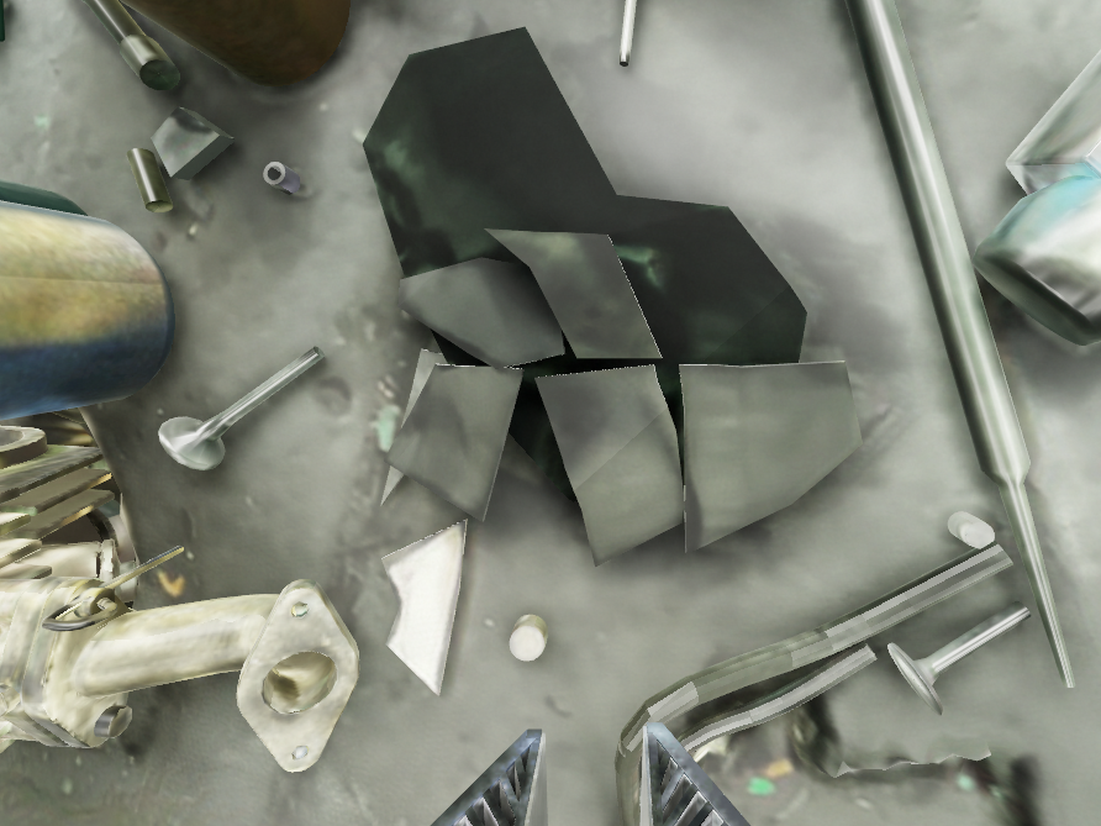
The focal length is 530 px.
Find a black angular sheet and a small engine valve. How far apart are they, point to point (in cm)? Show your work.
Black angular sheet: at (478, 152), depth ≈ 17.3 cm
Small engine valve: at (195, 452), depth ≈ 19.0 cm
Offset across the image ≈ 14.5 cm
Depth offset = 19.0 - 17.3 = 1.7 cm
Straight-line distance = √(offset across the image² + depth offset²) = √(14.5² + 1.7²) = 14.6 cm
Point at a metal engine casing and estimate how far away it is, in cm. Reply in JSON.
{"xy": [54, 632], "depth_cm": 15.9}
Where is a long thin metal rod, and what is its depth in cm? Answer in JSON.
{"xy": [896, 120], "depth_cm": 16.3}
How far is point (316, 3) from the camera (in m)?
0.173
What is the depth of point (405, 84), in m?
0.181
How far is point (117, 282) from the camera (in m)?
0.182
